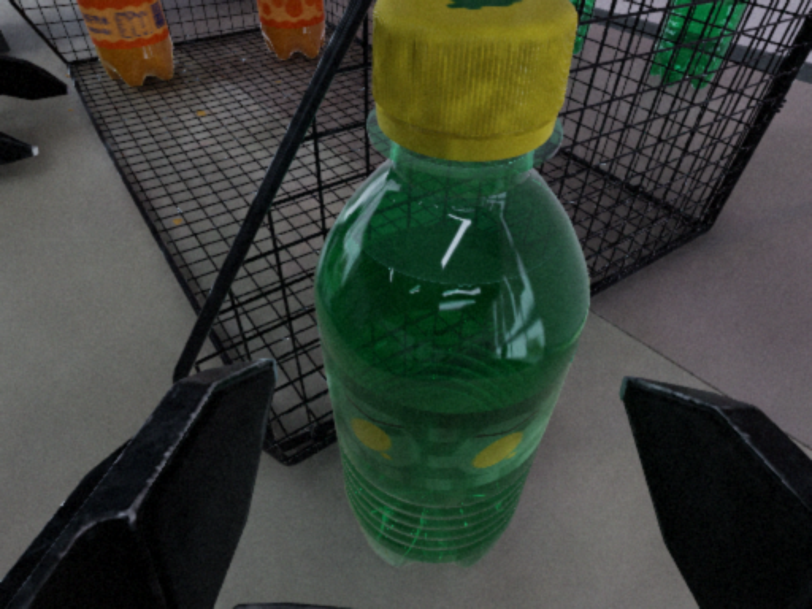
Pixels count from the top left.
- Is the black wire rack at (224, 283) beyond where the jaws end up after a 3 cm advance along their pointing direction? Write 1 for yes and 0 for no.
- 0
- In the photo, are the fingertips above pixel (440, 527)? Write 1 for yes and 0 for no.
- 1.
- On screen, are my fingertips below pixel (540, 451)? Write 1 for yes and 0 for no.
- 0.
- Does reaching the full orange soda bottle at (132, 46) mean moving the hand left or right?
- Left!
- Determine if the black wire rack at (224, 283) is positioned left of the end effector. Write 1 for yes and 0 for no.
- 1
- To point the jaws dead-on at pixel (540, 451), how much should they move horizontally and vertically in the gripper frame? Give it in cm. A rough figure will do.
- To line the gripper up with pixel (540, 451) in its own frame, it should move 4 cm to the right and 8 cm down.
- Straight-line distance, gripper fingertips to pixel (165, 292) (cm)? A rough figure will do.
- approx 20 cm
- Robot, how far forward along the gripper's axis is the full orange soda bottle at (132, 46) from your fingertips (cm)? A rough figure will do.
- Approx. 37 cm.
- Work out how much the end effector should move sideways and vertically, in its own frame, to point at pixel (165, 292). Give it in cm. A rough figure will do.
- Go 14 cm to the left and 5 cm down.
